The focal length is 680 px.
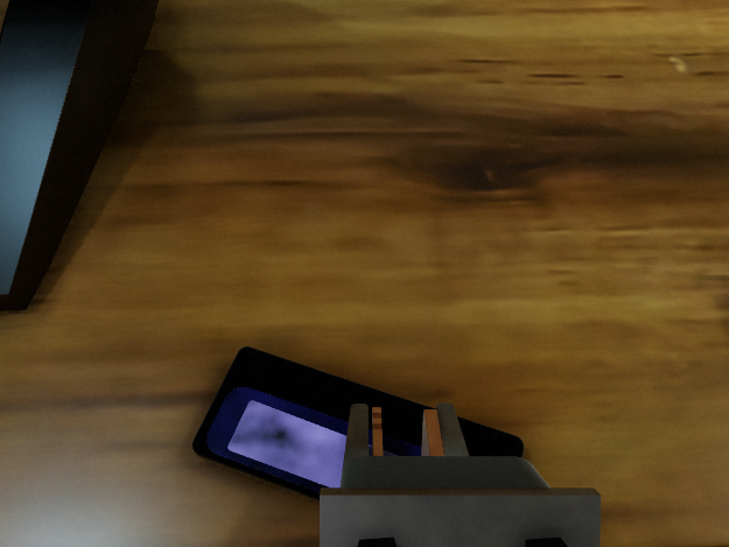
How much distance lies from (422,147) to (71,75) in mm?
115

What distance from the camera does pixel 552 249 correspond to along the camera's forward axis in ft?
0.69

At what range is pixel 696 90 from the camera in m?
0.25

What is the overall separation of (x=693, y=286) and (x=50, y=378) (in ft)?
0.62

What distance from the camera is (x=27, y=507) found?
16.9 cm

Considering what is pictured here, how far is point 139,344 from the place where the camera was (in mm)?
194

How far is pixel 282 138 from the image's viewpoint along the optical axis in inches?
9.33

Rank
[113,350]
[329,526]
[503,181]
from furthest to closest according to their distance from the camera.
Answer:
[503,181], [113,350], [329,526]

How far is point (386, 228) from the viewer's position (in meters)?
0.22

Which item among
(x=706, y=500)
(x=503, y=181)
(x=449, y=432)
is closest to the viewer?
(x=449, y=432)

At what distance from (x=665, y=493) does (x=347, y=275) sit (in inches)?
4.10

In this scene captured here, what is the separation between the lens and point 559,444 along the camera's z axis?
0.18 meters

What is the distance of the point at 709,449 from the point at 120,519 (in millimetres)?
152

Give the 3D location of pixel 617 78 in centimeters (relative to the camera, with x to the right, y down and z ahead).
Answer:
(9.4, -7.3, 25.3)

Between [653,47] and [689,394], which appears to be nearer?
[689,394]

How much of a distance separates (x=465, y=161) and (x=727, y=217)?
0.280ft

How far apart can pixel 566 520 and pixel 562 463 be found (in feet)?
0.38

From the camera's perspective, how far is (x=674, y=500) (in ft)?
0.56

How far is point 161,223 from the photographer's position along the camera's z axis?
0.22 metres

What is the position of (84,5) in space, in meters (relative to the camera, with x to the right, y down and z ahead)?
(-0.089, -0.085, 0.214)

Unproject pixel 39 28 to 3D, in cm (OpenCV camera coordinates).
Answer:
(-10.2, -7.7, 21.2)

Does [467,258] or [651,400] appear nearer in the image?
[651,400]
